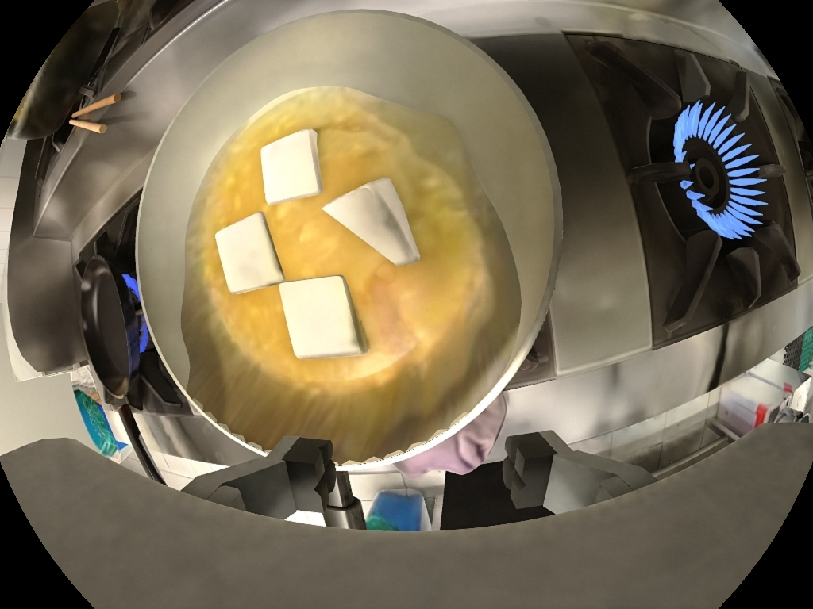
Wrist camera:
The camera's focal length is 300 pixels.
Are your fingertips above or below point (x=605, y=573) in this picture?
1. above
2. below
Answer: 1.
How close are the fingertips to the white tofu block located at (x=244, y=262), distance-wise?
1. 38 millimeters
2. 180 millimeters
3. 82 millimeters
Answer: 2.
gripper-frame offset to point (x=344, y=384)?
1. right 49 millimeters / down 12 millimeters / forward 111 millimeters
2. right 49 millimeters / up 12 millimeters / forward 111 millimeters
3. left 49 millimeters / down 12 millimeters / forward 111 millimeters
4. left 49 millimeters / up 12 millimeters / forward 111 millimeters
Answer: 3.
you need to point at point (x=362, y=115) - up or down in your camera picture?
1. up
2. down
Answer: 1.
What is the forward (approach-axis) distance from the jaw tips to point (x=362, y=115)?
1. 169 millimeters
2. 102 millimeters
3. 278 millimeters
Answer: 2.
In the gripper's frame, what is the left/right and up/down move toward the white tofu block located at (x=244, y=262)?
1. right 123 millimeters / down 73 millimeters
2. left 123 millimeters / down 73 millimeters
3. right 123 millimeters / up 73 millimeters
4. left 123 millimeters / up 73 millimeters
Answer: 4.
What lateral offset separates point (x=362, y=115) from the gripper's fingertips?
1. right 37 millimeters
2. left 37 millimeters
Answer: 2.
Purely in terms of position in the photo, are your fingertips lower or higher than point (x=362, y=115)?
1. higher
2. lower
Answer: 2.
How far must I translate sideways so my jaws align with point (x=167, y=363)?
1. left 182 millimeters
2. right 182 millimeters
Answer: 1.
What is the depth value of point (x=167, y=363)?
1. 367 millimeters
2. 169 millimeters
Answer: 2.
